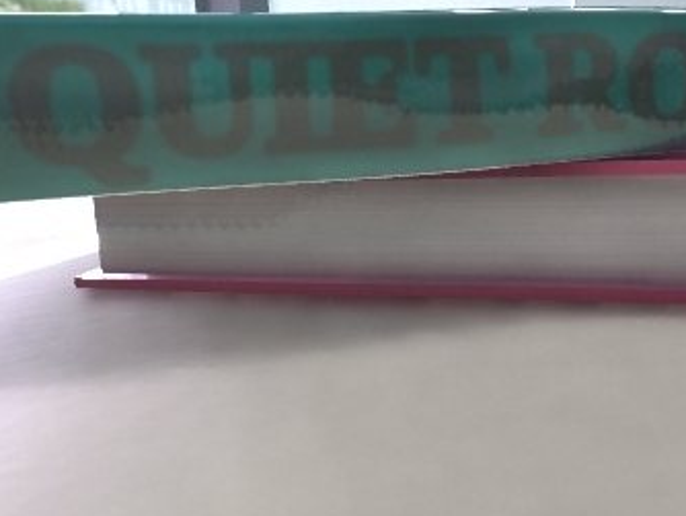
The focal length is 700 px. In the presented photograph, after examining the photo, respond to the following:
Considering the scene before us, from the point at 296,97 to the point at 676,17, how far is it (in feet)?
0.253

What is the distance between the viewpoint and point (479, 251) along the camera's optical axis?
6.02 inches

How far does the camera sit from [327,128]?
12.0 centimetres

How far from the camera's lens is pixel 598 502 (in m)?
0.075

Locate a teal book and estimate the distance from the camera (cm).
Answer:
(81, 120), 11.1 cm

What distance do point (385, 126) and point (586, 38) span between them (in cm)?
4.3

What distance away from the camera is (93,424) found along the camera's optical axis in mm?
102

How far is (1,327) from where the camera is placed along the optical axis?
15.3 cm

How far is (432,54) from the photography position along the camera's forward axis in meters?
0.122

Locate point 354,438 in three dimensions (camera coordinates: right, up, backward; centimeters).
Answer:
(0.2, -2.4, -9.3)

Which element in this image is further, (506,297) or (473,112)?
(506,297)

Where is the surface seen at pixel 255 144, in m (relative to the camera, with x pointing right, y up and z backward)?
(-0.015, 0.019, -0.119)

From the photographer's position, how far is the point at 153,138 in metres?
0.114

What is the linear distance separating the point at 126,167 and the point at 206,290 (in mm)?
60

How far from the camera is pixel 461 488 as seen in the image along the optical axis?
0.261ft

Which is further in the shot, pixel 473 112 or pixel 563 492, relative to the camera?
pixel 473 112

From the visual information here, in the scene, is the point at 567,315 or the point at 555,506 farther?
the point at 567,315
